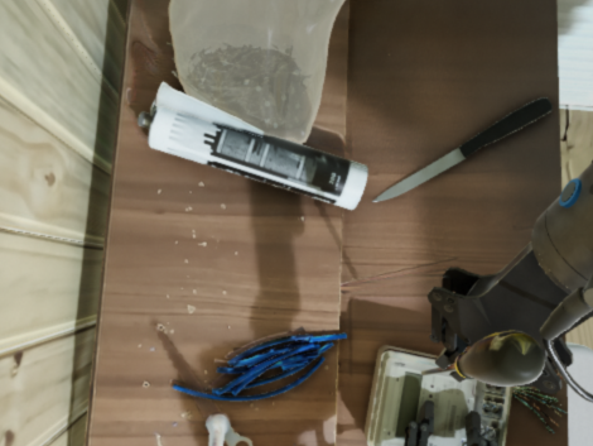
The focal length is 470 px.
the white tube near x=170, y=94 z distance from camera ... 18 inches
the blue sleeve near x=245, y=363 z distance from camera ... 19 inches
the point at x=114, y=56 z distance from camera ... 24 inches
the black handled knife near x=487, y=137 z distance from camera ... 21 inches
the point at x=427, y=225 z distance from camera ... 21 inches
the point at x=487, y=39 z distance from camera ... 22 inches
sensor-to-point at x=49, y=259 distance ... 18 inches
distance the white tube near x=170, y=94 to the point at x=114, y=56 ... 8 inches
